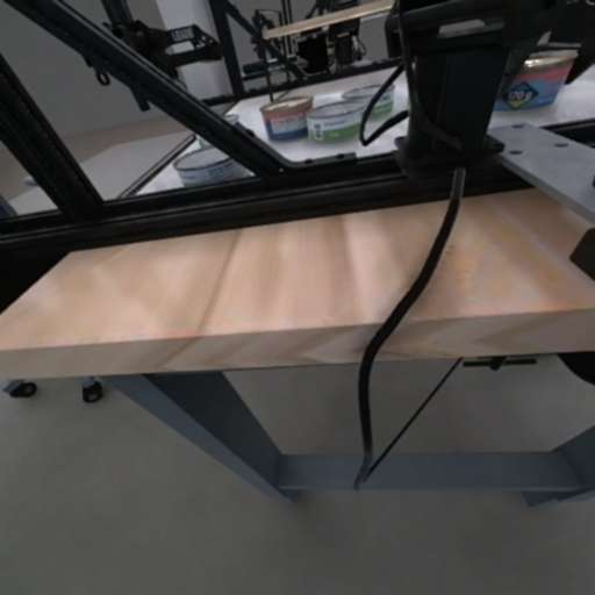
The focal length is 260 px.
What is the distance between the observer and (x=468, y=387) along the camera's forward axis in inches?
34.22

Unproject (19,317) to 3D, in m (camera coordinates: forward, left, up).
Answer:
(0.195, 0.208, -0.015)

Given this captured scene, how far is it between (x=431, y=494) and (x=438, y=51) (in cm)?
90.2

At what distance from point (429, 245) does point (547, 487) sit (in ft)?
2.08

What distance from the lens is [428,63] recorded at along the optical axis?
169mm

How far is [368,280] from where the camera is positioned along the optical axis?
15.9 centimetres

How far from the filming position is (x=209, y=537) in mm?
707

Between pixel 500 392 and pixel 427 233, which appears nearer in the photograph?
pixel 427 233

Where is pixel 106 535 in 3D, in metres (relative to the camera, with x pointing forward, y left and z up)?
(0.749, 0.551, -0.684)

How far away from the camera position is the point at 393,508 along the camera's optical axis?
2.250ft

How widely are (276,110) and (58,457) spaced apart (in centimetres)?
130.9

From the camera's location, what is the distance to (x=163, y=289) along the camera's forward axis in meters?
0.19

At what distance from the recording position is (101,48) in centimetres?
19.0

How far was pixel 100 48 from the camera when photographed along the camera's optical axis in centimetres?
19.0

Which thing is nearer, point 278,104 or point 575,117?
point 575,117

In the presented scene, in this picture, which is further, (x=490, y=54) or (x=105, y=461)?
(x=105, y=461)

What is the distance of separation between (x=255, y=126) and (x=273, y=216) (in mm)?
444
